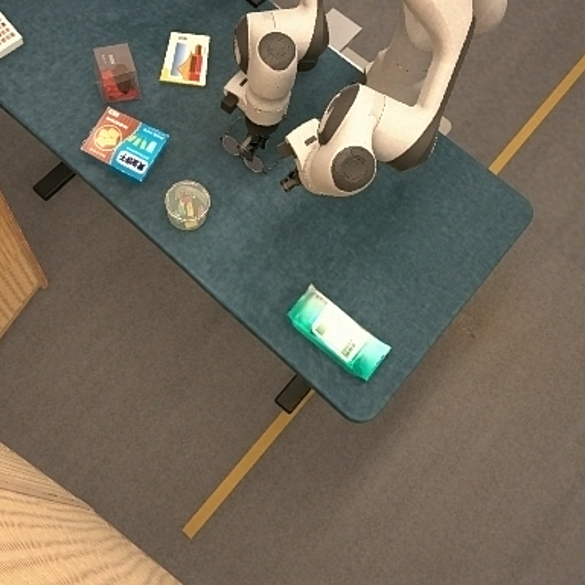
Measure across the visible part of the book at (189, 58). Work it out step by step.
Actual size: about 10.2 cm
Endpoints: (166, 56), (206, 61)
Size in pixels = sqrt((206 - 166)^2 + (61 - 56)^2) = 40 px
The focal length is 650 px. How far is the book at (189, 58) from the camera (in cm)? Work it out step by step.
Depth = focal length * actual size / size in pixels = 650 * 10.2 / 40 = 165.7 cm
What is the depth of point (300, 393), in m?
2.099
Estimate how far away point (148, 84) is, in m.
1.605
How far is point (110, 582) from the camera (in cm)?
101.6
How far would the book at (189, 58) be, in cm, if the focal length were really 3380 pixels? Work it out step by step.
Depth = focal length * actual size / size in pixels = 3380 * 10.2 / 40 = 861.9 cm
